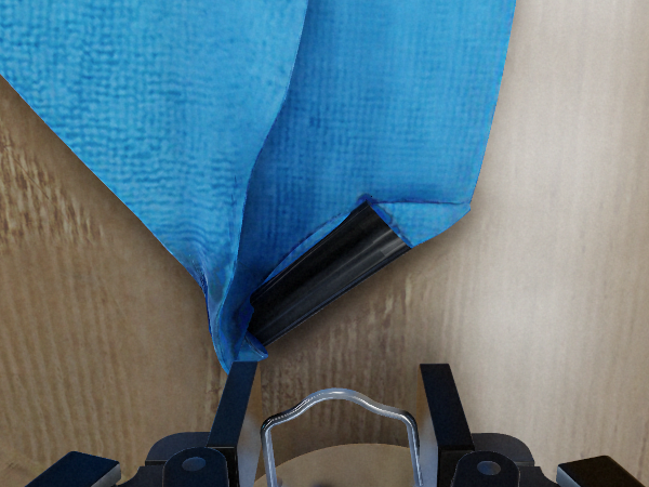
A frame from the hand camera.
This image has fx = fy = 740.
**Measure the straight-line distance from the spot at column 122, row 210 to the spot at column 23, row 221. Measure in centimetres. Format: JSON**
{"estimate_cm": 2.7}

**How far away from the viewer does the spot at column 648, row 275 sit? Measure in centimetres. Format: JSON**
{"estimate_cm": 20.3}

**Compute the depth of the spot at column 23, row 221 in camera coordinates. Measure in centimetres. Format: JSON**
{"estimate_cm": 20.5}

**The spot at column 400, row 285 — depth? Measure in centimetres. Format: JSON**
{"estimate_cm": 20.6}

**Find out if the spot at column 633, row 419 is farther than 30 cm from the camera
Format: JSON**
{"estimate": false}

**How far apart are the spot at column 648, row 275 and the spot at column 300, row 180 in real space, point to point? Measure in centimetres. Format: JSON**
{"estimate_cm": 10.0}

**Work out how far the spot at column 300, row 180 is from the camera's viewpoint. Measure in centimetres. Format: JSON**
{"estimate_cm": 19.5}

